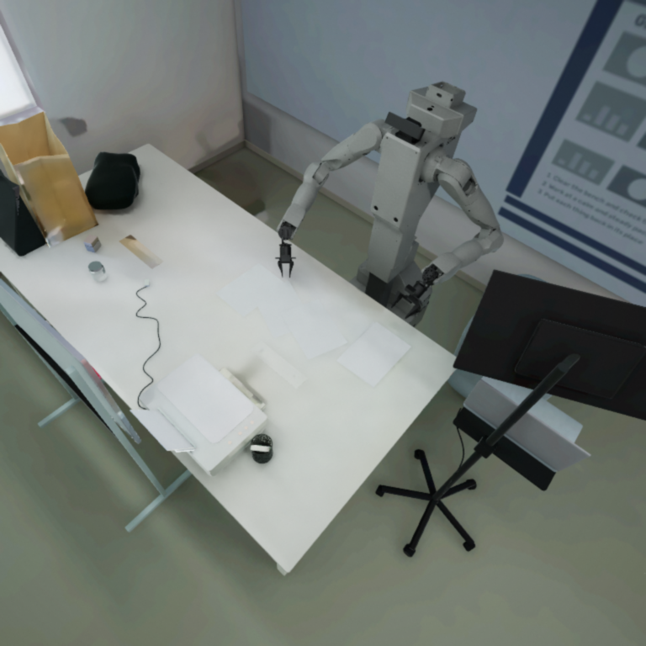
Between the spot at (290, 268) and the white printer near (221, 428), the object deeper in the scene is the spot at (290, 268).
As the crow flies, the paper sheet near (274, 302) to the spot at (290, 268) is 0.19m.
The estimated depth of the paper sheet near (274, 302) from the camera is 2.25m.
The photo places the whiteboard near (84, 390) at a depth of 1.40m.
